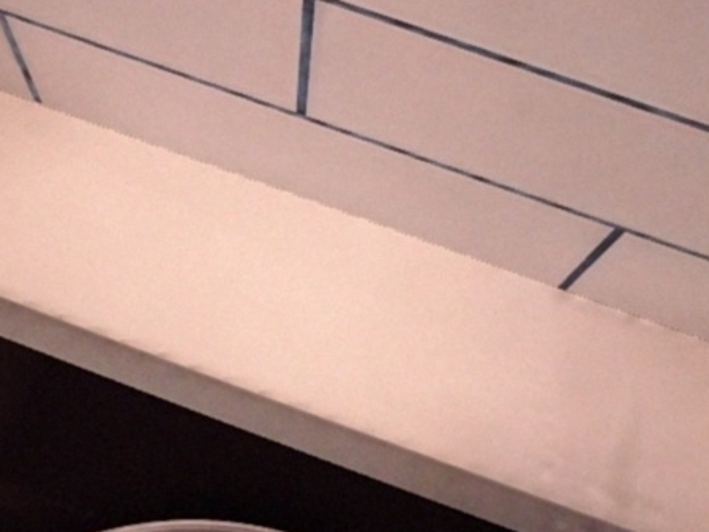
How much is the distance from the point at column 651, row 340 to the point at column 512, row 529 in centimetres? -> 4
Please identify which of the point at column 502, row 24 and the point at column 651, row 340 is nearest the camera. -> point at column 502, row 24
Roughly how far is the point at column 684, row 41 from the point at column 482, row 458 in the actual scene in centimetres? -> 10
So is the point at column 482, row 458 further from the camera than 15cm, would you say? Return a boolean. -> true
